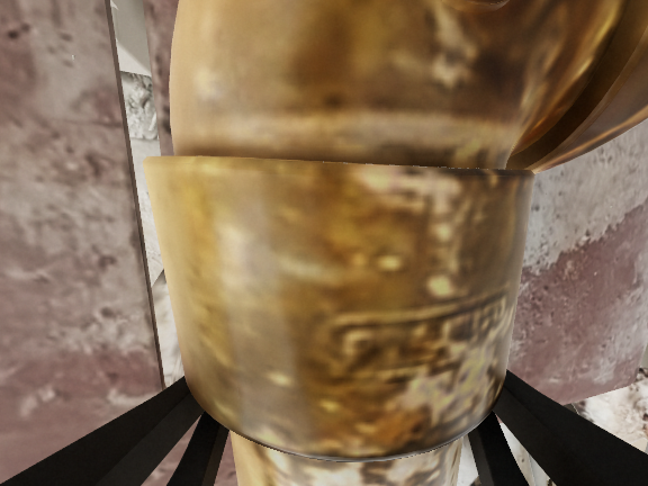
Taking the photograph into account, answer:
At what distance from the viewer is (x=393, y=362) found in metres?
0.051

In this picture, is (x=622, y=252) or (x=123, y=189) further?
(x=622, y=252)

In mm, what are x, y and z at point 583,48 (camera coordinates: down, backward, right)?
(-36, -55, 49)

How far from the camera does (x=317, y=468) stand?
2.76 inches

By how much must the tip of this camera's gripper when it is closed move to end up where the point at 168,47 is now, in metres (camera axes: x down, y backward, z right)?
(-0.110, -0.007, -0.064)

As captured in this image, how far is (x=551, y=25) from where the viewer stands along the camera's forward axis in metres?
0.050

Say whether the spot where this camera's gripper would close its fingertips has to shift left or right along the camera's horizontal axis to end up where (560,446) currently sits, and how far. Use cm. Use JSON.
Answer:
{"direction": "right", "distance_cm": 3.5}

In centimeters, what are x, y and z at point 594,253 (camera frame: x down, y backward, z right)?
(0.7, -20.3, 18.7)

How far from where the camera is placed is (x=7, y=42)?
0.354 feet

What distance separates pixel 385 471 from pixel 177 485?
0.058 m

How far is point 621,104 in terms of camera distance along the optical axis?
60 millimetres

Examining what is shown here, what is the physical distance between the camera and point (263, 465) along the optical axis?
0.256 ft

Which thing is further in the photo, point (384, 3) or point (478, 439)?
point (478, 439)

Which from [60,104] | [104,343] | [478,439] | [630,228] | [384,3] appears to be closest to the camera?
[384,3]

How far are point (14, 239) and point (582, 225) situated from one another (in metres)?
0.288

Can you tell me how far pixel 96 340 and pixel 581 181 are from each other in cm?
26.8

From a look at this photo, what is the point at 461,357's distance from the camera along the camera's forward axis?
5.5 centimetres

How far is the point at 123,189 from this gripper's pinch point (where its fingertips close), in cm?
10.4

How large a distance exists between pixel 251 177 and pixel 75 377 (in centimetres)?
14.7

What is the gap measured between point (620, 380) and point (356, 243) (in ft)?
1.135

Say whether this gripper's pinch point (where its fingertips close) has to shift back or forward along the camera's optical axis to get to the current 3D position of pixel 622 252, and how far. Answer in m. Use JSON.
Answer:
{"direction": "forward", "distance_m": 0.100}

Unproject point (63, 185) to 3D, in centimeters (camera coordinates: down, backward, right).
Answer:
(-2.1, -12.1, -9.3)

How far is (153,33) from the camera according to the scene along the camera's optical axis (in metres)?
0.116

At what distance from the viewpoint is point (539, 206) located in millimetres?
180

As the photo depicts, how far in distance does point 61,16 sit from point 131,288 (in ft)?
0.314

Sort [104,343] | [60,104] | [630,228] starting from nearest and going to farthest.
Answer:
[60,104] → [104,343] → [630,228]

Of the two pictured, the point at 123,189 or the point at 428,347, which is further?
the point at 123,189
